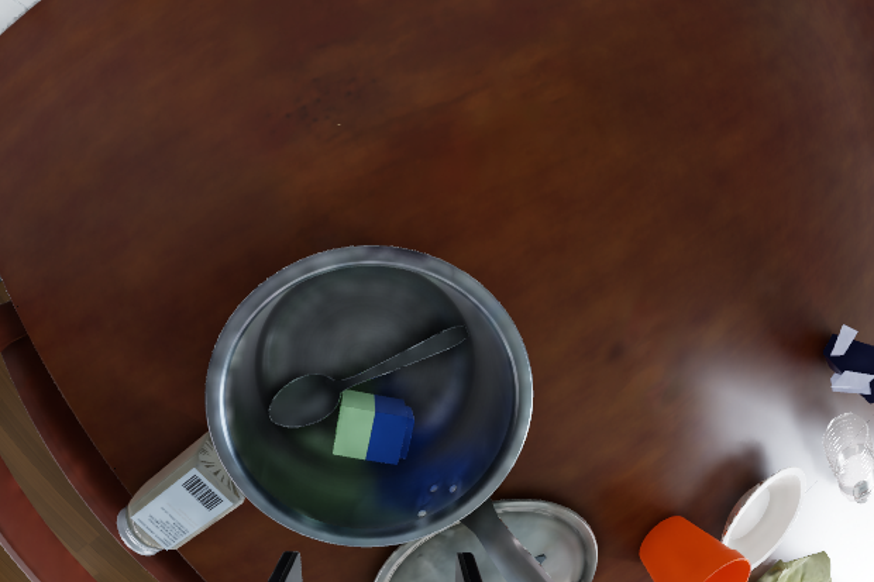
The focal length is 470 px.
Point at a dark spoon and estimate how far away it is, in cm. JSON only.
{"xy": [303, 410], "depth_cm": 27.8}
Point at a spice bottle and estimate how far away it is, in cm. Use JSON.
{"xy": [171, 515], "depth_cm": 24.6}
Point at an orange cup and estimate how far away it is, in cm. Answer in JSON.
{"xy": [712, 581], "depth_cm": 30.0}
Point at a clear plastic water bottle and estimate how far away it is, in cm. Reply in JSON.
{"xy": [853, 438], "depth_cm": 31.9}
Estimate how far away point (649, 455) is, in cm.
33.1
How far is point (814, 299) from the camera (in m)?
0.334
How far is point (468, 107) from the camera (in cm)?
27.3
